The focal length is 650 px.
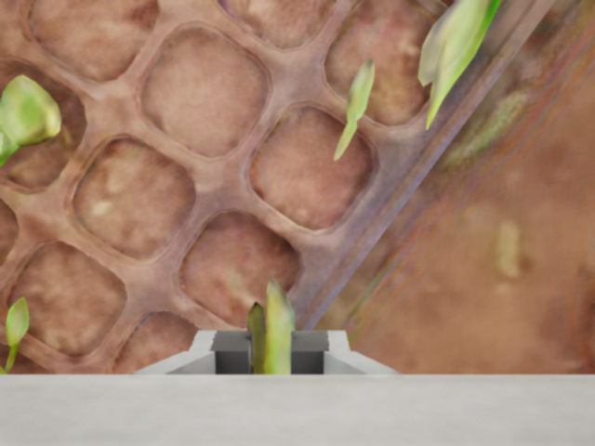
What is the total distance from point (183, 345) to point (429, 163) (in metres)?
0.103

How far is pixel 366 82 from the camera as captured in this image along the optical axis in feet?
0.668

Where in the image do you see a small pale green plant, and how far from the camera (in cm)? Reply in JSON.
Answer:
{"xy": [25, 111], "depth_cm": 20.1}

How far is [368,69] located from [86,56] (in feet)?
0.293

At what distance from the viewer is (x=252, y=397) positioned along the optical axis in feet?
0.370

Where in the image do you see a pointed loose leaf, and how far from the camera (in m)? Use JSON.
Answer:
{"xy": [438, 53], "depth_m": 0.202}

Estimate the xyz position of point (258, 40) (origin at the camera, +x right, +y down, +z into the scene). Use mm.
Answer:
(-12, -57, 204)

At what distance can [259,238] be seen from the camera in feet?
0.718

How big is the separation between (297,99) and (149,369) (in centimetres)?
10.1

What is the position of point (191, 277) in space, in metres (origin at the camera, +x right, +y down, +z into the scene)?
(-0.036, 0.019, 0.221)

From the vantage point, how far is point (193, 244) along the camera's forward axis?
22.0 cm

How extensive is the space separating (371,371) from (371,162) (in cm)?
9.0

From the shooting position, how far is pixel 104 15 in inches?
8.00

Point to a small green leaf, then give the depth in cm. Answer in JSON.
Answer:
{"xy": [13, 326], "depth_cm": 21.4}

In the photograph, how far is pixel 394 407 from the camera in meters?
0.109

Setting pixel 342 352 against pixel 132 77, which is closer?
pixel 342 352

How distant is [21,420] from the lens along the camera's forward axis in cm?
10.5

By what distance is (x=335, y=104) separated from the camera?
20.8cm

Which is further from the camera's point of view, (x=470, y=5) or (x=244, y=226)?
(x=244, y=226)

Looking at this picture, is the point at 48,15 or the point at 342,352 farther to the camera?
the point at 48,15
